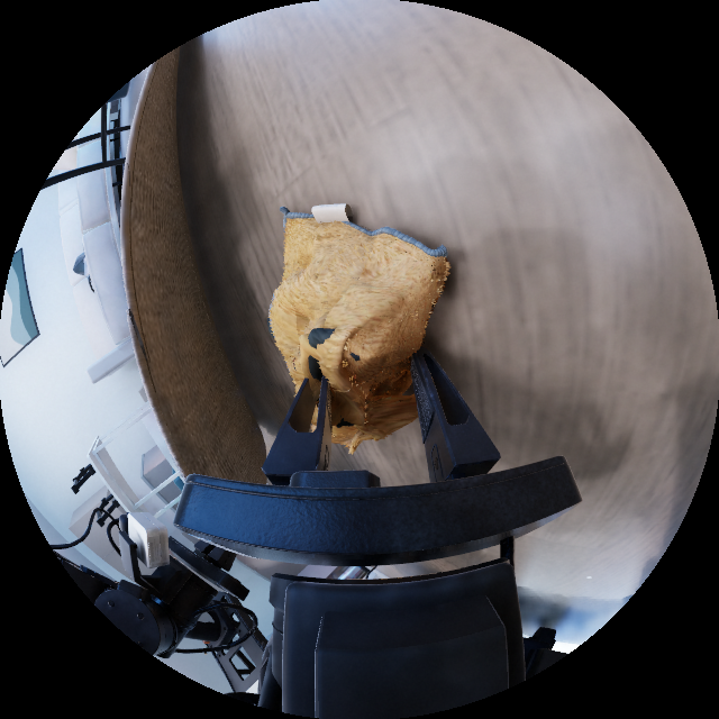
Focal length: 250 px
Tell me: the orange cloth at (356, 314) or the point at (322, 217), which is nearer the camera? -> orange cloth at (356, 314)
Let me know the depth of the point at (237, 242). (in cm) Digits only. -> 20.6
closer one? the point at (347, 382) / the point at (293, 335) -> point at (347, 382)
